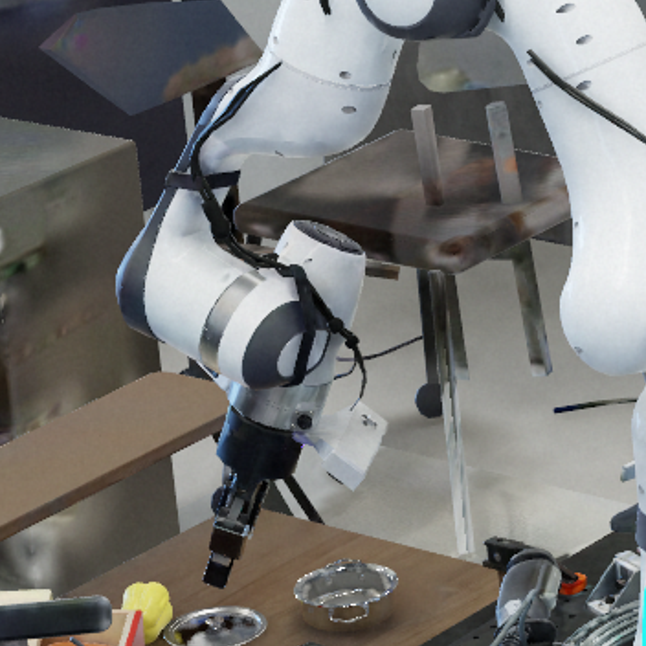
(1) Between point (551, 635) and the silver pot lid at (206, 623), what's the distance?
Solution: 0.48 m
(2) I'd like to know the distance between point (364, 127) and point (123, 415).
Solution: 0.78 m
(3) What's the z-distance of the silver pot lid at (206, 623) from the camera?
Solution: 4.48 m
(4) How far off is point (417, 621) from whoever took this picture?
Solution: 4.46 m
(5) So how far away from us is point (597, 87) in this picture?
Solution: 3.83 m
